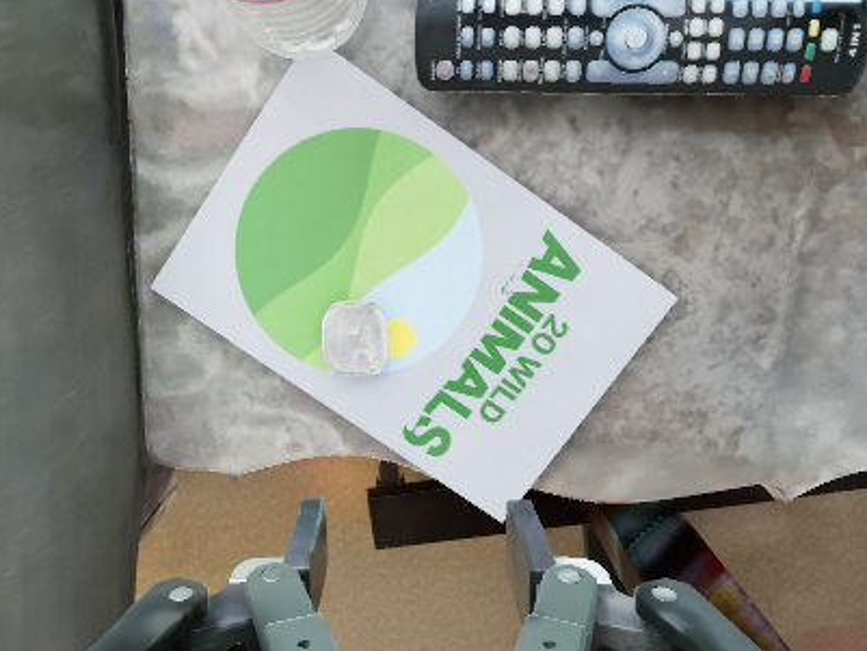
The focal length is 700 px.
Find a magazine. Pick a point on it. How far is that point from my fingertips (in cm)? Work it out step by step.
Where the fingertips would meet: pixel (416, 526), depth ≈ 20.3 cm
Magazine: pixel (472, 373), depth ≈ 36.7 cm
Forward = object depth - fingertip depth = 36.7 - 20.3 = 16.4 cm
Right of the fingertips ≈ 3.3 cm
Down from the fingertips ≈ -2.5 cm
Total distance = sqrt(forward^2 + right^2 + down^2) = sqrt(16.4^2 + 3.3^2 + (-2.5)^2) = 16.9 cm
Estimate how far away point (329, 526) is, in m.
1.010
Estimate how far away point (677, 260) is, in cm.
36.0
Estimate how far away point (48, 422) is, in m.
0.294
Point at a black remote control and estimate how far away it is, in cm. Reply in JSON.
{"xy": [632, 29], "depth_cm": 30.9}
